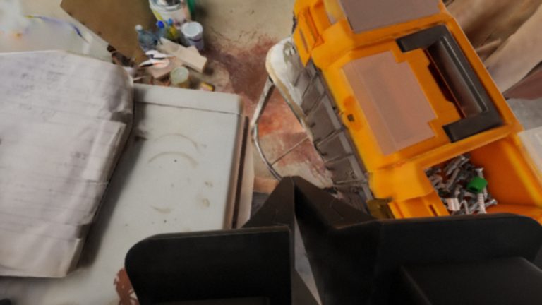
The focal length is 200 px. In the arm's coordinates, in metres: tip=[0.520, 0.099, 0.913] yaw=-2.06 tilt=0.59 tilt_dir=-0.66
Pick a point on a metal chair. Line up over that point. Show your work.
Metal chair: at (281, 49)
Going straight down, the gripper lands at: (254, 199)
Offset right in the image ~ 0.060 m
Offset up in the image ~ 0.332 m
Image right, in the arm's axes = (cos(yaw), sin(yaw)) = (cos(-2.06), sin(-2.06)) = (-0.470, -0.883)
Image up, in the arm's axes = (-sin(yaw), cos(yaw)) = (0.883, -0.470)
Move = offset right * image right + offset up * image up = 0.060 * (-0.470, -0.883) + 0.332 * (0.883, -0.470) = (0.265, -0.209) m
Goal = tip + move = (0.520, 0.099) + (0.265, -0.209) = (0.785, -0.110) m
Length of the move = sqrt(0.265**2 + (-0.209)**2) = 0.337 m
Lined up to begin with (within 0.02 m)? 0.337 >= 0.02, so no
